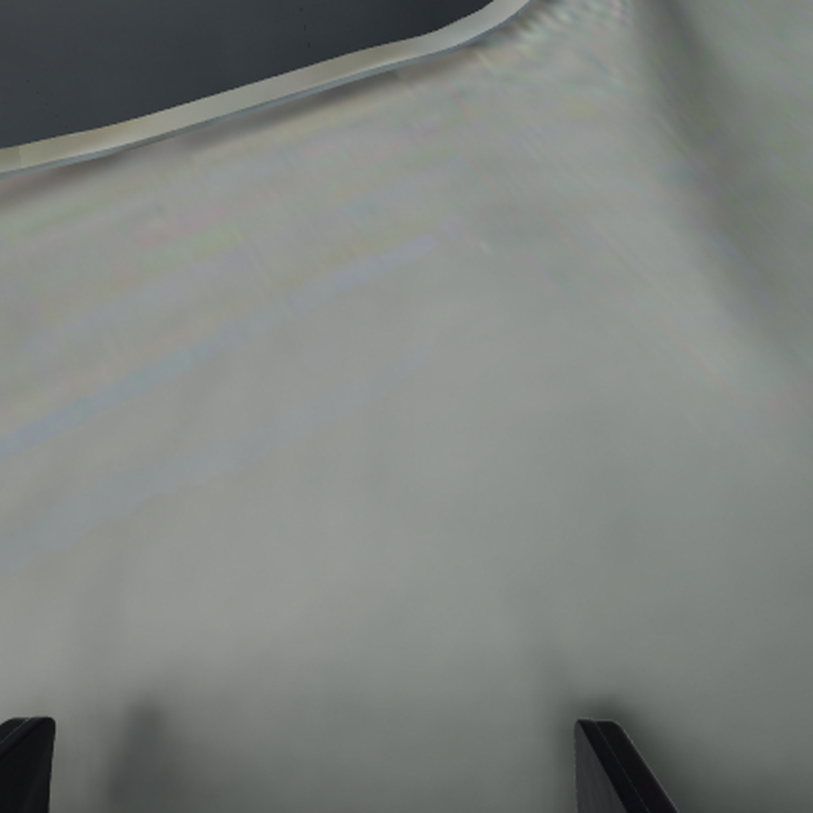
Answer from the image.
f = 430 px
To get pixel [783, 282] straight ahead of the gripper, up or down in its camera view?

Up.

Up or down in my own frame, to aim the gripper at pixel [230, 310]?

Up.

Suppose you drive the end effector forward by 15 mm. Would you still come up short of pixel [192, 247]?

Yes.

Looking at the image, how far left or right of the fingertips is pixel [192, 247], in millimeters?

Left 51 mm.

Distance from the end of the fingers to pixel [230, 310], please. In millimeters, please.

~98 mm.

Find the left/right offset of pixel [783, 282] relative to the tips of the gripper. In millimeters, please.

Right 119 mm.

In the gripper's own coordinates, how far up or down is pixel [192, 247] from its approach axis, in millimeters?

Up 107 mm.

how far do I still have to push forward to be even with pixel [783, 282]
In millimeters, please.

~27 mm.

